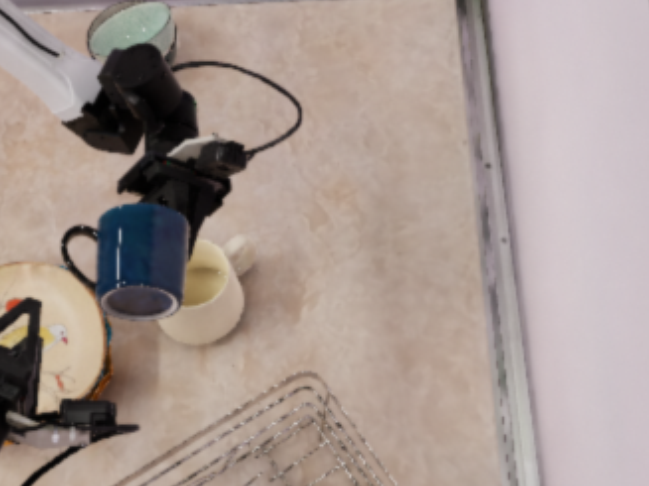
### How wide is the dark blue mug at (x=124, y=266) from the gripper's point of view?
About 0.4 feet.

